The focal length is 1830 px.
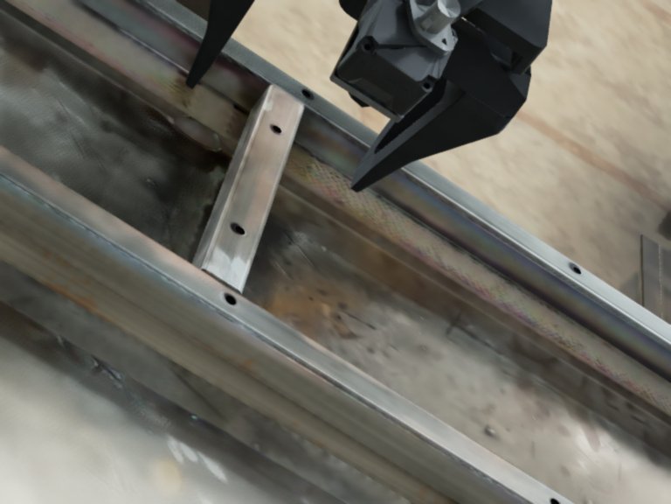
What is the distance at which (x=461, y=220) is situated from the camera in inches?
28.07

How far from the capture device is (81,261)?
0.573 metres

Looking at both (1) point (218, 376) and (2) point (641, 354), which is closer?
(1) point (218, 376)

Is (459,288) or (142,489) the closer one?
(142,489)

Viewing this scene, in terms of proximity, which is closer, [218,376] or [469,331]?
[218,376]

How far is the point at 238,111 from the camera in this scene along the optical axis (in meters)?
0.706

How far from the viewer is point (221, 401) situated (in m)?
0.608

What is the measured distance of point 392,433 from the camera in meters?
0.591

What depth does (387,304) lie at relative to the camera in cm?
70.6

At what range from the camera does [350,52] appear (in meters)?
0.537

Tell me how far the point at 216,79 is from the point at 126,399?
16.2 centimetres

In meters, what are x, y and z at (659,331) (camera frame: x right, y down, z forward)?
(0.129, 0.032, 0.732)

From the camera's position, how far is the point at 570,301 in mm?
725

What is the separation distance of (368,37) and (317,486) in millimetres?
159

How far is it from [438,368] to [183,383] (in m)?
0.128

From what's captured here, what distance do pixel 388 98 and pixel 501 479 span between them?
0.451 ft

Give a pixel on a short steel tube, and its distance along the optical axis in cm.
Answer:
(243, 215), 62.0 cm

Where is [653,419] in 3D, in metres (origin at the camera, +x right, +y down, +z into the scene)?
(0.132, 0.069, 0.758)
